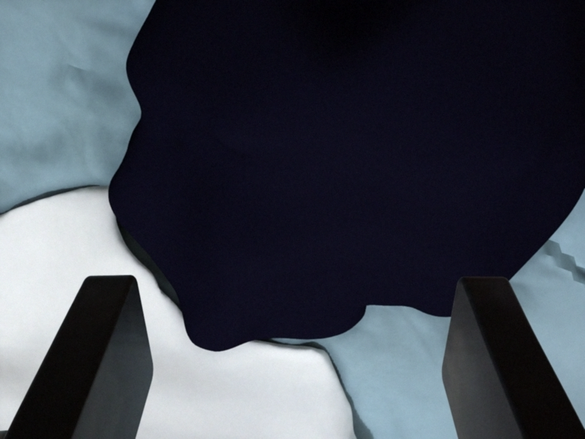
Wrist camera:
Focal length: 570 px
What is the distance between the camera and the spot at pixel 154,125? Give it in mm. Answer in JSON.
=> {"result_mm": 290}
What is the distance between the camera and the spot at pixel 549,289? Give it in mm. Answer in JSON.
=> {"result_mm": 371}
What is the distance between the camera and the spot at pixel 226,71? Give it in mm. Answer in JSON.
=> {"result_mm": 231}
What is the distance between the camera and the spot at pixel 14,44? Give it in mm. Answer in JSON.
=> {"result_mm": 320}
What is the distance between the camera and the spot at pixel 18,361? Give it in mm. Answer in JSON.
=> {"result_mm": 377}
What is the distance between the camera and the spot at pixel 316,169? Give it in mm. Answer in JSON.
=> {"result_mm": 251}
